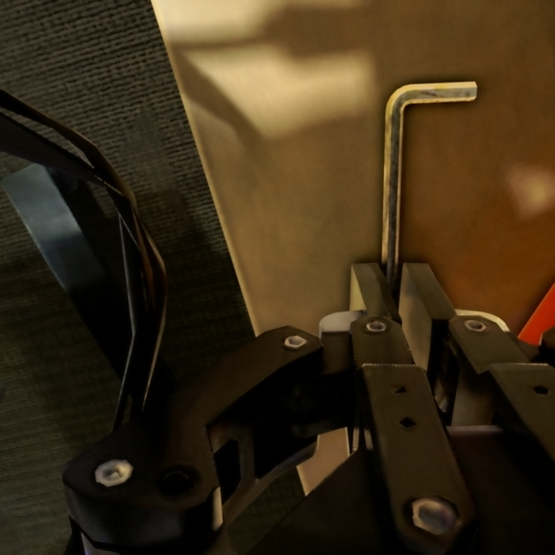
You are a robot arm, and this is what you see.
Taking depth into account, what's the distance between the small metal hex key located at 390,243 and the surface at 81,189 (mm)?
874 millimeters
What is the depth value of the surface at 215,190 (mm)?
158 millimeters
Depth check: is the surface at 325,396 in front of the small metal hex key located at 390,243 from the camera's point of view? (Y/N)
Y
i need the depth for the surface at 393,218
Answer in mm.
156 millimeters
Compute the depth of the surface at 426,191 in camera coordinates. Answer in mm.
158 millimeters
In this picture, how far from the camera is the surface at 81,189 (mm)?
944 millimeters
